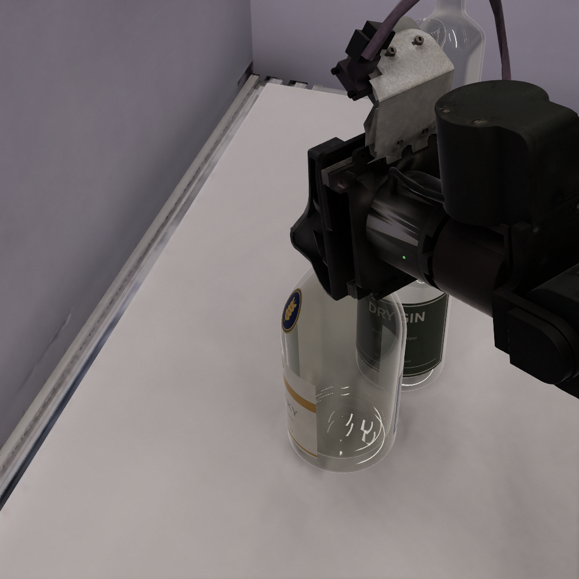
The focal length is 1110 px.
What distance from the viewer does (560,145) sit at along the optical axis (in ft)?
1.726

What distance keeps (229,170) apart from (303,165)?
0.078 m

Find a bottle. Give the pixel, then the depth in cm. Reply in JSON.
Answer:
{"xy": [332, 384], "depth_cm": 76.5}

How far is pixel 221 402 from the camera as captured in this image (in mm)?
918

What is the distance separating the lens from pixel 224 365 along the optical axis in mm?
949

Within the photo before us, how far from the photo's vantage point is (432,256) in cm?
60.7

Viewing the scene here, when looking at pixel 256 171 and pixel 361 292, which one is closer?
pixel 361 292

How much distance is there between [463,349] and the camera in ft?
3.141

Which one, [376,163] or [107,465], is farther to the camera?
[107,465]

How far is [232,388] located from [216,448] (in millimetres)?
64

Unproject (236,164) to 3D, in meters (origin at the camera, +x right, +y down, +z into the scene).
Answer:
(-0.055, -0.131, 1.157)

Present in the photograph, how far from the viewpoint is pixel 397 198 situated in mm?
628

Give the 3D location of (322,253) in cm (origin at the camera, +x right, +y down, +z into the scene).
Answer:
(2.0, -2.2, 68.9)

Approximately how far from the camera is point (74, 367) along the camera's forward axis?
0.988 metres

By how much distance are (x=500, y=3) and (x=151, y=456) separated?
45.1cm

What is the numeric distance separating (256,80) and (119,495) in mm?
619

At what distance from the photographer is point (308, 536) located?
82.2 centimetres
